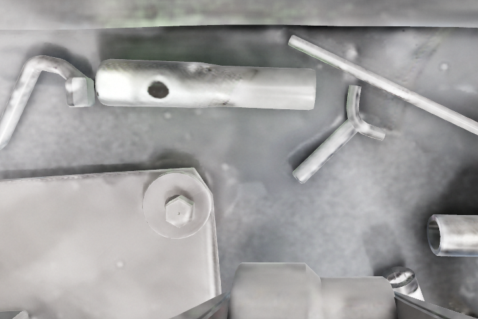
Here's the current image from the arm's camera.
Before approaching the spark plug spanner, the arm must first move 54 millimeters to the left and 32 millimeters up.
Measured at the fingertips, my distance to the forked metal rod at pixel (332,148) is 90 millimeters.
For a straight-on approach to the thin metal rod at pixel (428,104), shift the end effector 63 millimeters to the right and 22 millimeters up.
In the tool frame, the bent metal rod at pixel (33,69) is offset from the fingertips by 128 millimeters to the left, 37 millimeters up and 103 millimeters forward.
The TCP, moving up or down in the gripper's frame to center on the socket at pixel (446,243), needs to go 33 millimeters down.
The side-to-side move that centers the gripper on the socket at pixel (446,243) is 69 millimeters to the right.
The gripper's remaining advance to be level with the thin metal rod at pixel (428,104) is 95 millimeters.
